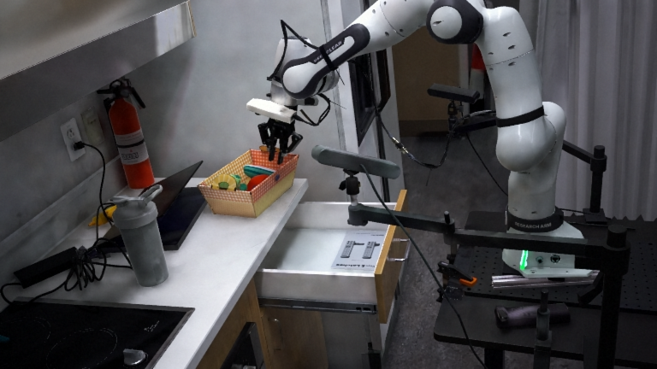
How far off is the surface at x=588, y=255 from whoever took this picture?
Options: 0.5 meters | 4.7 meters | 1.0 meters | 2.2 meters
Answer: 1.0 meters
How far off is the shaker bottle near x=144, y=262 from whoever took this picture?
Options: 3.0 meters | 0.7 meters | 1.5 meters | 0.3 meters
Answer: 1.5 meters
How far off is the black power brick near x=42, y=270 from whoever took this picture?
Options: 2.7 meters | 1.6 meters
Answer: 1.6 meters
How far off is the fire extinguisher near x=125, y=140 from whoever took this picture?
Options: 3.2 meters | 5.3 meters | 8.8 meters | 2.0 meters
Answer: 2.0 meters
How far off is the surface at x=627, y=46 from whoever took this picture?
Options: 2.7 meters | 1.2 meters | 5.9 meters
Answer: 2.7 meters
